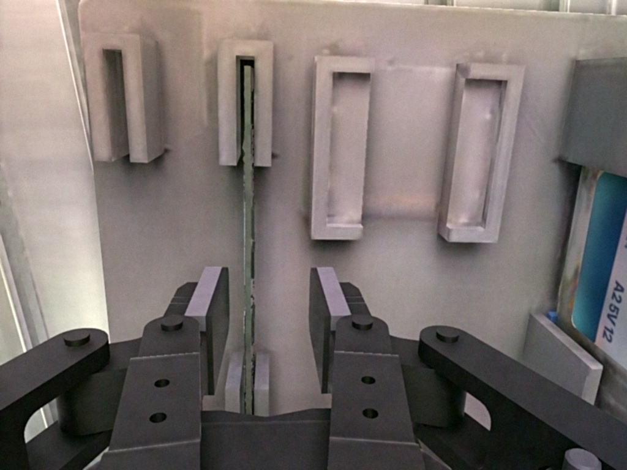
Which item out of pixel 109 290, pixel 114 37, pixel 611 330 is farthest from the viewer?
pixel 109 290

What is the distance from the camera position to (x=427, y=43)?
0.537 feet

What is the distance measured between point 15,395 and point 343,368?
0.186 ft

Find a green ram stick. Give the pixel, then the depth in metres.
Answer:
[248, 257], 0.150 metres

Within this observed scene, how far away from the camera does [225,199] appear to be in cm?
17.4

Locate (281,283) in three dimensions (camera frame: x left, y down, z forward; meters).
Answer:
(0.012, 0.018, 0.185)

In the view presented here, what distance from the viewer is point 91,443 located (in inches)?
4.06

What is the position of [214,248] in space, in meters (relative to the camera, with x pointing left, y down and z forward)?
(0.036, 0.005, 0.179)

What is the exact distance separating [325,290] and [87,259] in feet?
0.328

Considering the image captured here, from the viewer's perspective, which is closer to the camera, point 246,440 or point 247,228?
point 246,440

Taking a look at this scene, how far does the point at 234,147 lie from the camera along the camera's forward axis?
0.475 ft

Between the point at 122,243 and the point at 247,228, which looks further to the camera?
the point at 122,243

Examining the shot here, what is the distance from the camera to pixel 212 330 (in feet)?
0.396

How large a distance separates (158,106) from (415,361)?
0.362 feet

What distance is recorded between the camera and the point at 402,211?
0.591 ft

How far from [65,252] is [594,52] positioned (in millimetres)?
199

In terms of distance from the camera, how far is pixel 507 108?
15.9cm

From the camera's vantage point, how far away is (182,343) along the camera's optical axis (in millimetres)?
104
